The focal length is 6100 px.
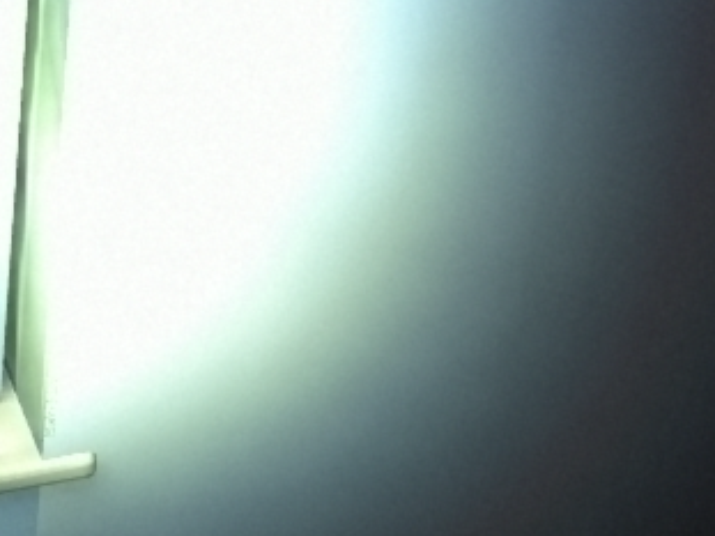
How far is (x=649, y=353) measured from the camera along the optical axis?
3950 millimetres

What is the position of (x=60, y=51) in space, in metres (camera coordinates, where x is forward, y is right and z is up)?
(3.592, -0.174, 0.127)

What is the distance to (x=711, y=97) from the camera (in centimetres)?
379.2

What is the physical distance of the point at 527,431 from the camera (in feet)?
13.012

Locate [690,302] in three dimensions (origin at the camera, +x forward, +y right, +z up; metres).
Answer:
(3.927, 0.215, -0.022)

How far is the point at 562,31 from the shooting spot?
3.704 metres

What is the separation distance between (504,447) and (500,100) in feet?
1.066

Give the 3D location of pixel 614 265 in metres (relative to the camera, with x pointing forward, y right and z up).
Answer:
(3.877, 0.164, 0.001)

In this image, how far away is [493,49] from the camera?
3696mm

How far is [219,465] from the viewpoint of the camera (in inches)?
153.13

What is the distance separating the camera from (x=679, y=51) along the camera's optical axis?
375.2 centimetres

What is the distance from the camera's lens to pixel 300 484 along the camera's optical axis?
392.9cm

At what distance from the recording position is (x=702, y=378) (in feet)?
13.079
